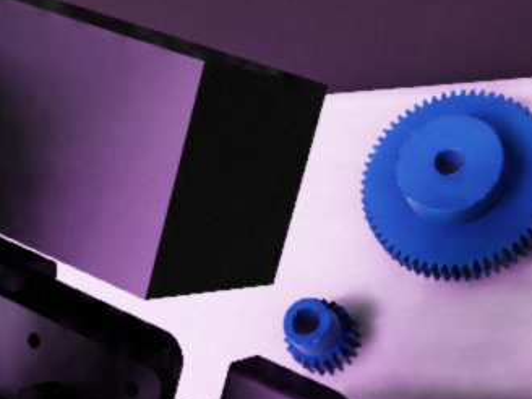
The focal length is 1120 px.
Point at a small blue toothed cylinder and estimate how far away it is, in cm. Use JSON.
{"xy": [328, 347], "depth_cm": 33.4}
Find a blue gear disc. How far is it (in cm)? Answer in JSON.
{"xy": [466, 216], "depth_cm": 33.3}
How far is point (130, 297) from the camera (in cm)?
37.8
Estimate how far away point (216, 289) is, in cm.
12.6
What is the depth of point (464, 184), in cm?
33.1
